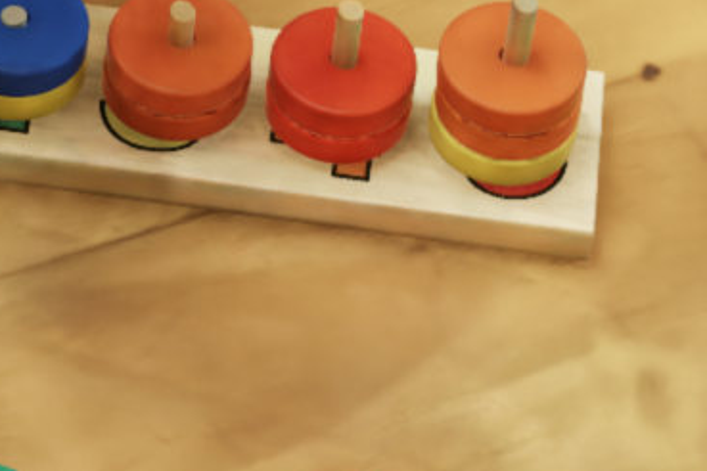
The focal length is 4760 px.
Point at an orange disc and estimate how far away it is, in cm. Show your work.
Location: (539, 104)
Edge pixels: (437, 68), (586, 68)
Size in pixels = 586 − 437 = 149 px
Real size ≈ 3.6 cm
Distance = focal length × real size ÷ size in pixels = 4760 × 3.6 ÷ 149 = 115.0 cm
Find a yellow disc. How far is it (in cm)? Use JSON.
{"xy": [531, 167], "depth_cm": 116.6}
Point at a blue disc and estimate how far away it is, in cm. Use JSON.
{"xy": [35, 48], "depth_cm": 117.1}
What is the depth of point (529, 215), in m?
1.166
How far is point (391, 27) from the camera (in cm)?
117.9
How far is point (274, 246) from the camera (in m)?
1.174
